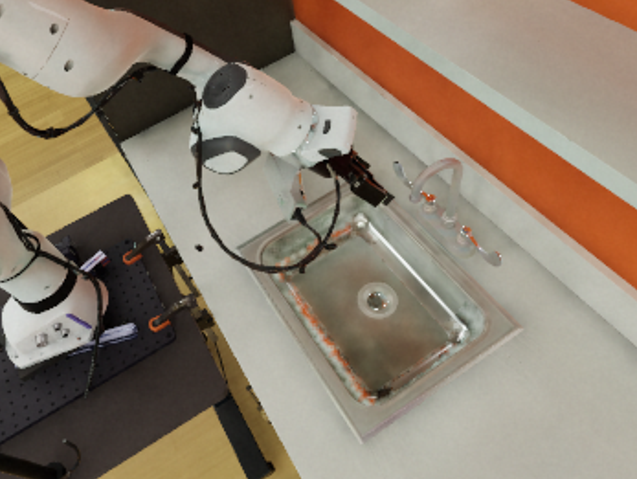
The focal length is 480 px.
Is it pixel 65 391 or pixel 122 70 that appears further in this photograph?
pixel 65 391

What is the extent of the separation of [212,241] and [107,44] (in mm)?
634

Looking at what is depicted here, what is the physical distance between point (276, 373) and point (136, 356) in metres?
0.287

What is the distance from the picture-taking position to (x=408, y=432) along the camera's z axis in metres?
0.863

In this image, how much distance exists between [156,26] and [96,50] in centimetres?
12.6

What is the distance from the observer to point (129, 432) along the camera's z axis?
89.7 centimetres

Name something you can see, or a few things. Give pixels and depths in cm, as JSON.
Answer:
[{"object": "faucet spout", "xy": [447, 162], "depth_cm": 85.6}]

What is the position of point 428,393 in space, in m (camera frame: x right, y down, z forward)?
(0.186, 0.267, 0.891)

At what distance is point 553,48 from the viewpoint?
59.8cm

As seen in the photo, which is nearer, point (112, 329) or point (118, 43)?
point (118, 43)

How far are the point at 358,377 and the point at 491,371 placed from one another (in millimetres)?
259

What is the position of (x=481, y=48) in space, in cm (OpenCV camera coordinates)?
(19.8, -23.7, 60.7)

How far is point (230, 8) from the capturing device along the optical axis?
123.2cm

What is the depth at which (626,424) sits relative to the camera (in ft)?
2.771

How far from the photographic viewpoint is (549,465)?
823mm

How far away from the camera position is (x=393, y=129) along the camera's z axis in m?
1.205

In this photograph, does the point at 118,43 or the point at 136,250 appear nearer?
the point at 118,43

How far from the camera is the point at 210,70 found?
26.88 inches
